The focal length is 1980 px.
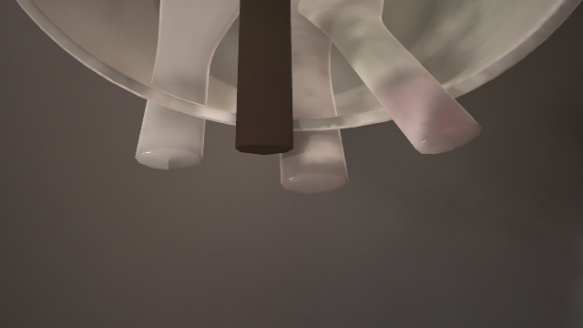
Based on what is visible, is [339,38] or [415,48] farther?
[415,48]

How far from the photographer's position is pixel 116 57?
20.21 inches

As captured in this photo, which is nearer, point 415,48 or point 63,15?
point 63,15

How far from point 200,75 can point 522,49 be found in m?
0.08

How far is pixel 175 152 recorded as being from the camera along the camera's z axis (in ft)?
1.53

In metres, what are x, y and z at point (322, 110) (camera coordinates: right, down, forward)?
(0.008, -0.013, 0.492)

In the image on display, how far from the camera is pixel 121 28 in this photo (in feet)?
1.80

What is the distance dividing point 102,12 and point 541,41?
12.8 centimetres

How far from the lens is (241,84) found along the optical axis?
481mm

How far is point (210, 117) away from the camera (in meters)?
0.48

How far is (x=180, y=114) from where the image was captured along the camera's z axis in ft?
1.58

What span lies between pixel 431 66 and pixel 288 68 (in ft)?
0.24

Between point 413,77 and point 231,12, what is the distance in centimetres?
8.7

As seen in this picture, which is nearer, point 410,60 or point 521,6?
point 410,60

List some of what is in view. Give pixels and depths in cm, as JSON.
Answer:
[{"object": "dark utensil", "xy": [264, 37], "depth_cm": 49.0}]

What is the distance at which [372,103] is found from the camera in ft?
1.75

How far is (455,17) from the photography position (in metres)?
0.57

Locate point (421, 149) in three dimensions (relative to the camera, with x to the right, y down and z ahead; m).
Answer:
(0.029, -0.003, 0.444)
